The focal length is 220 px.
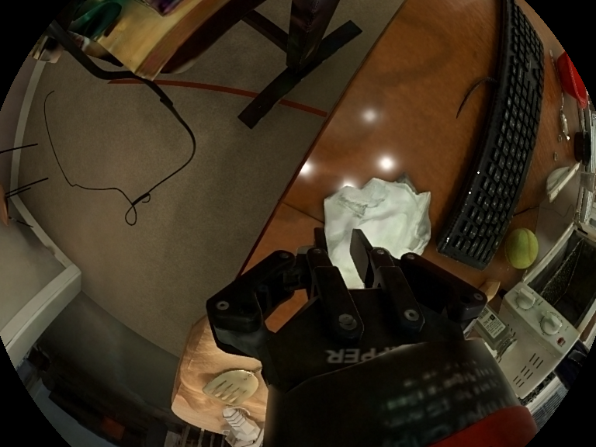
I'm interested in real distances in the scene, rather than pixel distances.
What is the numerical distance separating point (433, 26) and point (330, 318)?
0.964ft

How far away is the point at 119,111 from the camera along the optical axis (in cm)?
75.4

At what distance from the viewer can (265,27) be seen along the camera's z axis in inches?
20.16

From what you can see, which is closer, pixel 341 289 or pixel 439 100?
pixel 341 289

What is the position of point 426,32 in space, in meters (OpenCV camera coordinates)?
(0.138, -0.205, 0.142)

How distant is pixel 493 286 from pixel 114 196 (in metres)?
1.510

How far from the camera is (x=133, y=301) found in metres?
1.166

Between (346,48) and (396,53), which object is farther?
(346,48)

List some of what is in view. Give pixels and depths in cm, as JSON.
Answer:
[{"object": "yellow tennis ball", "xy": [526, 240], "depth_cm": 19.3}, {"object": "black keyboard", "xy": [496, 209], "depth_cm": 20.2}, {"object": "thick black cord", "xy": [109, 74], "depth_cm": 11.1}, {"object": "grey jar", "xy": [499, 335], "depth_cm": 22.0}]

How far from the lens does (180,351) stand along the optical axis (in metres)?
1.362

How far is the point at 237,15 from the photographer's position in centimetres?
15.4

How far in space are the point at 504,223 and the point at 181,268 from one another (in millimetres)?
1310

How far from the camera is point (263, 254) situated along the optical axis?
0.719ft

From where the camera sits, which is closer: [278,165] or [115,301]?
[278,165]

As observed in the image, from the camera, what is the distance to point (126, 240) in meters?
1.005

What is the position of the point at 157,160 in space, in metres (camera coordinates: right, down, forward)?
(-0.672, -0.304, 0.875)

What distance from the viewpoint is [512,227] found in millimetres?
237

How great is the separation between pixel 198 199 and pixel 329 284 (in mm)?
1009
